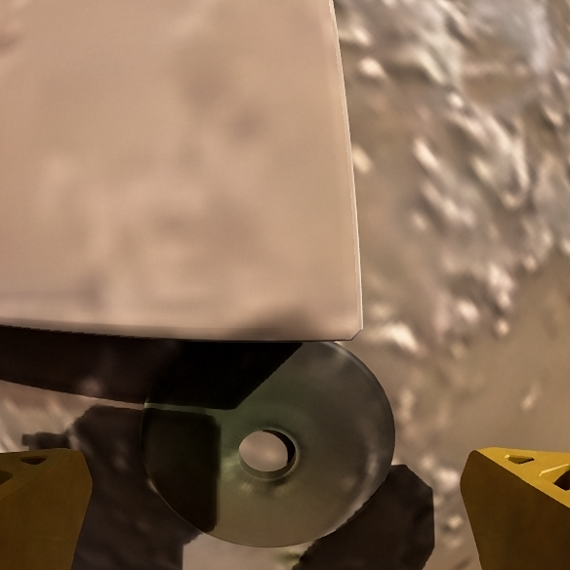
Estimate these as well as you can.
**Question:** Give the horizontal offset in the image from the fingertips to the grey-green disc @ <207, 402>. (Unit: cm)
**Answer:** left by 1.8 cm

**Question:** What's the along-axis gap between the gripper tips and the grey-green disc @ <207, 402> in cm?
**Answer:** 2.3 cm

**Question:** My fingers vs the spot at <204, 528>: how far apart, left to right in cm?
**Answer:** left by 2.1 cm

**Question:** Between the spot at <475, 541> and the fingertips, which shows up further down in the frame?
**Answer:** the spot at <475, 541>

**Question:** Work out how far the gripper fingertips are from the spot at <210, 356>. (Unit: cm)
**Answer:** 3.7 cm

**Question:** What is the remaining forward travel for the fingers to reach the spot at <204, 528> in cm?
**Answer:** 1.0 cm

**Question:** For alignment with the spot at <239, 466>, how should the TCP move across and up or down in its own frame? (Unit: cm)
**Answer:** left by 1.0 cm; down by 1.1 cm

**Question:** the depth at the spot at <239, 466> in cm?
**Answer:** 9.7 cm

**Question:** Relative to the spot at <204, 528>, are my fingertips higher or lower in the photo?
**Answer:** higher

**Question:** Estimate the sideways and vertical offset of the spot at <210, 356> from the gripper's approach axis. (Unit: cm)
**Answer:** left by 1.7 cm; up by 2.0 cm

